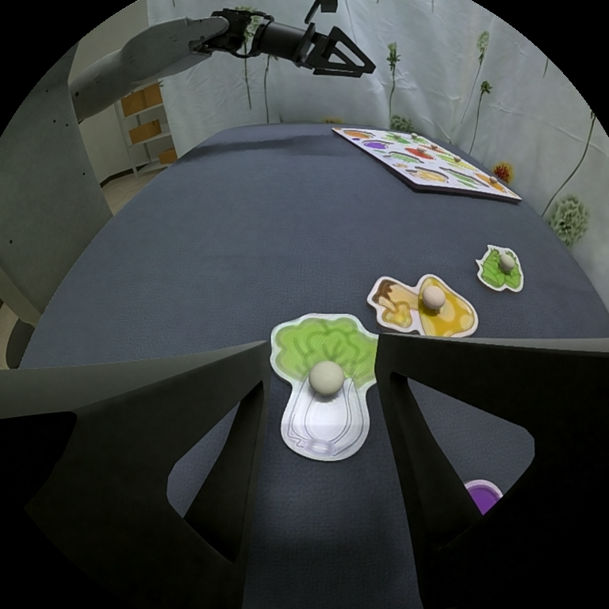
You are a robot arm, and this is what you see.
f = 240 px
farther object (the spot at x=300, y=432 | the white vegetable puzzle board at x=385, y=151): The white vegetable puzzle board at x=385, y=151
farther object (the spot at x=110, y=372 | the spot at x=264, y=297): The spot at x=264, y=297
farther object (the spot at x=132, y=336 | the spot at x=71, y=293): The spot at x=71, y=293
